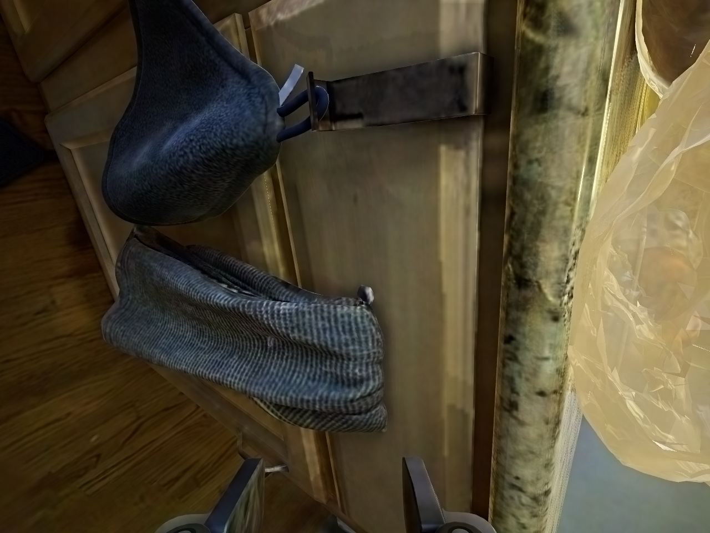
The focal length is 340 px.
- What's the distance to the blue pot holder at [172, 172] from the camera position? In millimeters, please. Number only.
= 230
- What depth does the camera see the gray towel at [233, 325] at? In millimeters, please. Number only.
= 255
- What is the distance between the spot at pixel [510, 367] and the gray towel at [233, 325], measured point to point? In millimeters, please. Number only.
= 191
